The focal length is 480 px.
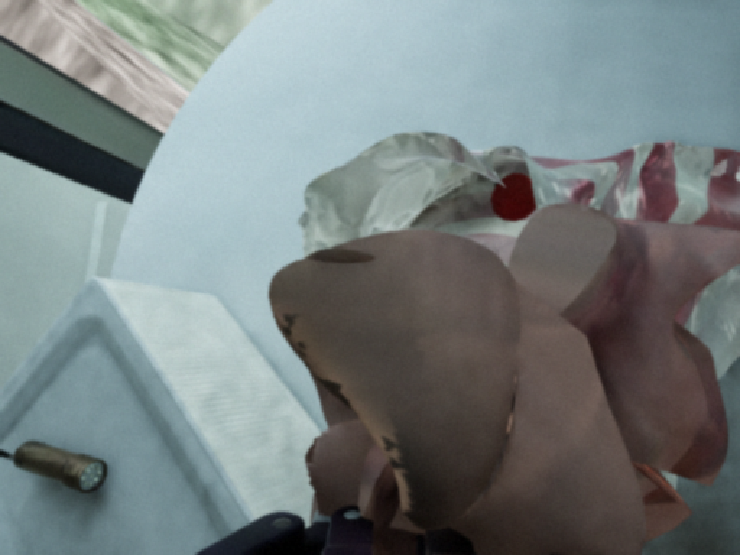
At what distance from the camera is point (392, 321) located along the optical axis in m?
0.13

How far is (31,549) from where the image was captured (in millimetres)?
438

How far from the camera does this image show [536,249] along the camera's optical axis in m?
0.20

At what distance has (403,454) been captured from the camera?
11.8 centimetres

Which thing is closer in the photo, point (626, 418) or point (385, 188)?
point (626, 418)

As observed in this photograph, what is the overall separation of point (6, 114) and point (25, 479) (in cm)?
121.1

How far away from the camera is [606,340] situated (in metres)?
0.20

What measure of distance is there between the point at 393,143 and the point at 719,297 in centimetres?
26.7

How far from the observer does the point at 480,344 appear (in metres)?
0.13

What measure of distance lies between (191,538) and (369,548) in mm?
329

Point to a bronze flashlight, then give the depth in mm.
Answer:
(93,474), 408 mm

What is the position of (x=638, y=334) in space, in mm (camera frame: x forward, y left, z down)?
(202, -112, 24)

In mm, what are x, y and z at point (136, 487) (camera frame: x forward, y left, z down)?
(405, 196, 177)

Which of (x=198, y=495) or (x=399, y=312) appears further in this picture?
(x=198, y=495)

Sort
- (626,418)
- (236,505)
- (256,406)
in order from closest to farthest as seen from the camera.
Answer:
(626,418), (236,505), (256,406)

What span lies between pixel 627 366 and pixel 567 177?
167 millimetres

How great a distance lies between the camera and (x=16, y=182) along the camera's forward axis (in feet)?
4.16

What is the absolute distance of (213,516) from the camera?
1.207 feet
